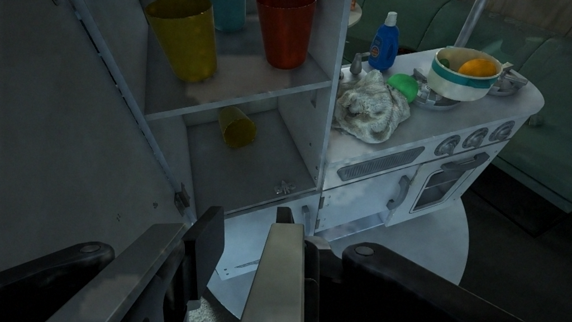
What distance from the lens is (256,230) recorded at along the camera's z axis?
0.560m

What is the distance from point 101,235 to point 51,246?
5.2 centimetres

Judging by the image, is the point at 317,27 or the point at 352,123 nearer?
the point at 317,27

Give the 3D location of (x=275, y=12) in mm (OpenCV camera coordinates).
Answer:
(-12, -171, 304)

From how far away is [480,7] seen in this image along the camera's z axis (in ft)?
2.108

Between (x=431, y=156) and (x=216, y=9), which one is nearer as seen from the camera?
(x=216, y=9)

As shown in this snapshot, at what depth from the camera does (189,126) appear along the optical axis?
0.659 m

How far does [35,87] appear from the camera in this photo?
6.49 inches

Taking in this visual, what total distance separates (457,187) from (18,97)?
891 millimetres

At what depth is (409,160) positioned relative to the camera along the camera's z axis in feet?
1.826

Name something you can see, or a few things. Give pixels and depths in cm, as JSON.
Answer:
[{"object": "cream pot", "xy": [454, 85], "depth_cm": 51.8}, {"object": "blue bottle", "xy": [384, 48], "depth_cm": 62.7}, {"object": "crumpled cloth", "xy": [372, 109], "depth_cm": 51.0}, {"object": "yellow cup", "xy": [185, 25], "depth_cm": 28.7}]

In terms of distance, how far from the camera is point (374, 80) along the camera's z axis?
55.4 centimetres

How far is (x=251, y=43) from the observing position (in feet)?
1.405

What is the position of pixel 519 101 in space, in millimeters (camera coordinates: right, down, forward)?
(519, -132, 587)

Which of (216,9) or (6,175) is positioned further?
(216,9)

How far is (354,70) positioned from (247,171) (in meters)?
0.341

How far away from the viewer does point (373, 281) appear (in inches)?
2.49

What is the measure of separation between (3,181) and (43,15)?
0.123 metres
